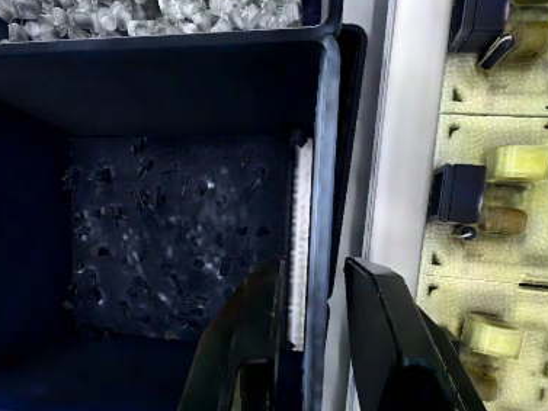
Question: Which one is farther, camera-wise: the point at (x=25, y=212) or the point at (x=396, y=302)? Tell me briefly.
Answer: Probably the point at (x=25, y=212).

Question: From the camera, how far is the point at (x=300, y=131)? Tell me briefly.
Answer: Estimated at 5.3 inches.

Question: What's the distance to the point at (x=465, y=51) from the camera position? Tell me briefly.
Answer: It's 5.4 inches away.

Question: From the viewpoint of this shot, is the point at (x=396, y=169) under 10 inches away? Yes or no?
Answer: yes

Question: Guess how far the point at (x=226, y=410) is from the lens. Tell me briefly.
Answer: It's about 1.8 inches away.

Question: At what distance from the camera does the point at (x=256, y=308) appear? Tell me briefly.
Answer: Roughly 2.6 inches from the viewpoint.

